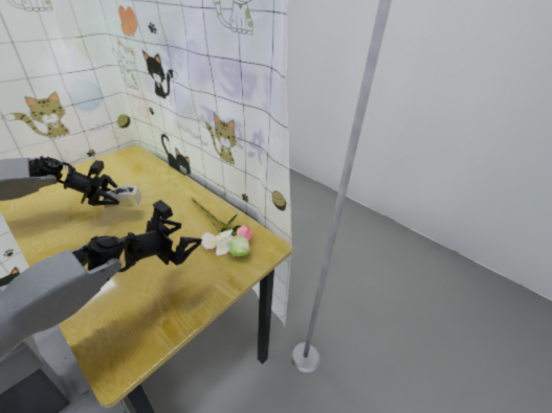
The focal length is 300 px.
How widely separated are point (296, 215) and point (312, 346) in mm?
978

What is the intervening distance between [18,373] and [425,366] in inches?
60.88

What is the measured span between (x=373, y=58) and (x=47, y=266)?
762 mm

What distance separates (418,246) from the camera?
2055 millimetres

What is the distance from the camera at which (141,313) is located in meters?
0.753

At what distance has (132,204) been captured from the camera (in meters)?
0.975

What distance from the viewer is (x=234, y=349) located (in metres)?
1.440

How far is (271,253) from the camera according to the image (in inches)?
36.77

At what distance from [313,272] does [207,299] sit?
1120 millimetres

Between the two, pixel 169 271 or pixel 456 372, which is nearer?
pixel 169 271

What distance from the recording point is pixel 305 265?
6.130ft

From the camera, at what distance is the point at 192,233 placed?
98.1 centimetres

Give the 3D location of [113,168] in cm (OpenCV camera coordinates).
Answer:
(-70.6, -16.4, 126.0)

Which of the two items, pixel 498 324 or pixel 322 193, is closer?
pixel 498 324

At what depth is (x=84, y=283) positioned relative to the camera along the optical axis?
55.8 cm

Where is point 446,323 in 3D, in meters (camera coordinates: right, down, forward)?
(0.886, 0.607, 1.620)

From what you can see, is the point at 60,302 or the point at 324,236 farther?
the point at 324,236
